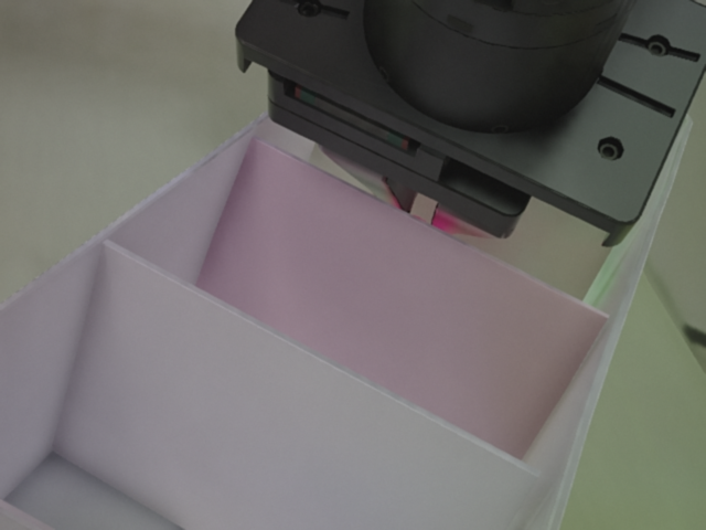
[request] I'd like the distance from the camera to pixel (481, 417). (in mm) Digits only.
[reply] 306
[request] I'd like the distance from the camera to pixel (387, 135). (in mm) Digits only.
[reply] 251
[request] I'd like the distance from the camera to pixel (473, 317). (in mm) Digits only.
[reply] 294
[request] I'd like the distance from the camera to pixel (343, 221). (in mm) Digits only.
[reply] 297
[request] I'd like the distance from the camera to pixel (535, 326). (in mm) Digits only.
[reply] 288
[request] I'd like the distance from the camera to pixel (370, 18). (in mm) Digits only.
[reply] 239
[request] How far is pixel (135, 304) from where the picture was taken, in mm? Digits only.
[reply] 241
